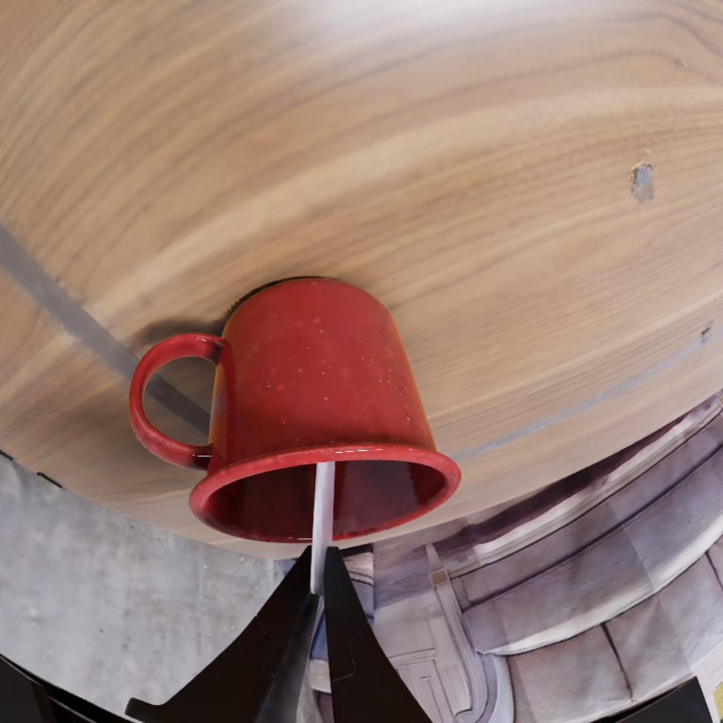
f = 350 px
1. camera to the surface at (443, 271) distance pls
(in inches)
about 5.7in
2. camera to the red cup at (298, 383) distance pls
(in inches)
about 3.8in
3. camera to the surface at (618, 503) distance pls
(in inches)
about 15.8in
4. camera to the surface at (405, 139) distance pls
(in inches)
about 3.9in
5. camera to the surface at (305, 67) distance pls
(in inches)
about 3.0in
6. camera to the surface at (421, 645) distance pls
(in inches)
about 15.5in
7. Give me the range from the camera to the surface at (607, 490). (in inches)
about 16.6in
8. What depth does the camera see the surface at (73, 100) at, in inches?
about 2.4in
